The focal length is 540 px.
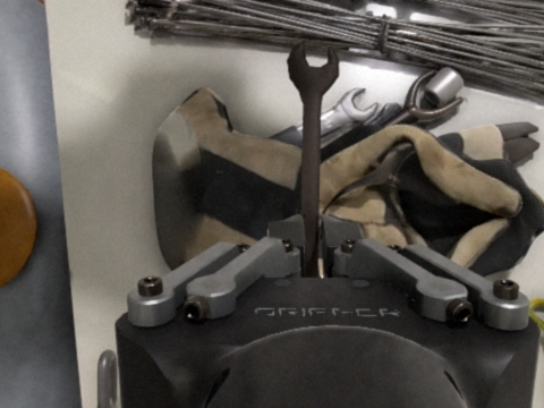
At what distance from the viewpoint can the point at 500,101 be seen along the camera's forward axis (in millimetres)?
344

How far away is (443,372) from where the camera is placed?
9.1 centimetres

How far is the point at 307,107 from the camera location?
0.229 m

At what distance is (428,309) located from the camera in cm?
11.8

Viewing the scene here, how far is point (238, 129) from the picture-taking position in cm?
35.1

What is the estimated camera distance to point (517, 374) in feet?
0.359

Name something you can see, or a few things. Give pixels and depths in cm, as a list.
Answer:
- silver wrench (345, 118): 34.2 cm
- dark open end wrench (309, 91): 22.8 cm

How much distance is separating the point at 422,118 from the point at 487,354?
0.248 m

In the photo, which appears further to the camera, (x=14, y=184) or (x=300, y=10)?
(x=14, y=184)

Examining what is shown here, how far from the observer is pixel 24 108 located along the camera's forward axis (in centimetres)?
41.7

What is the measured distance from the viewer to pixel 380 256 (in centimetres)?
14.0

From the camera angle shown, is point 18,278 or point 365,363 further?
point 18,278

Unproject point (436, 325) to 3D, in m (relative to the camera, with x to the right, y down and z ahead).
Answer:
(0.036, 0.026, 0.116)

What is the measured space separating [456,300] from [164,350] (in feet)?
0.202

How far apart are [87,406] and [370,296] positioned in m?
0.261

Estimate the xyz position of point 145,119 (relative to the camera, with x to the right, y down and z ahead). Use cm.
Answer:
(-8.3, -5.6, 35.5)

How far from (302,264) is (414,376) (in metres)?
0.094

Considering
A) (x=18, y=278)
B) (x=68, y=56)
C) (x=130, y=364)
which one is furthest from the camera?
(x=18, y=278)
